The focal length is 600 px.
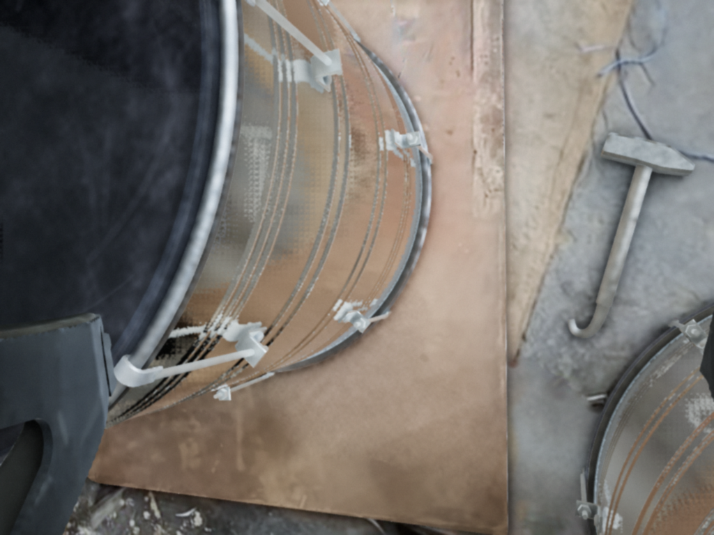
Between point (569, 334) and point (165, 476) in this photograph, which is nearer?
point (569, 334)

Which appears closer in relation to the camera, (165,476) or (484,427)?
(484,427)

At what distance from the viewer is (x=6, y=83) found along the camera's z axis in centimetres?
29.6

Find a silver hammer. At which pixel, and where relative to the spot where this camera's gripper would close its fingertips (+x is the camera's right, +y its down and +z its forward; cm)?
(636, 148), offset (27.2, -13.1, 51.3)

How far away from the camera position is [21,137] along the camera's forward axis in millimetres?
293

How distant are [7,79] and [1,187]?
54mm

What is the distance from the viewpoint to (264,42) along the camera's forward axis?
312mm

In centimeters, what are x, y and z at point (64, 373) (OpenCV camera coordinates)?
(-3.6, 1.3, 7.4)

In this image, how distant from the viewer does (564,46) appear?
2.130ft

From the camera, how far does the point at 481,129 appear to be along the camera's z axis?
26.14 inches

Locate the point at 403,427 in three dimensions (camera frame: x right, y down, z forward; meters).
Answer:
(0.053, 0.184, 0.689)

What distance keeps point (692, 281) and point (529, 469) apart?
261mm

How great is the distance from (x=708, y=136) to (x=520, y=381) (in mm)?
315

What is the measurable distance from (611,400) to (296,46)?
0.481m

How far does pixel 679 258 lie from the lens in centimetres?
61.3

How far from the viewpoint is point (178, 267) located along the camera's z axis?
27.1 cm

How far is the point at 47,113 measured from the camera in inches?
11.34

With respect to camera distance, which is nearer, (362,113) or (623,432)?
(362,113)
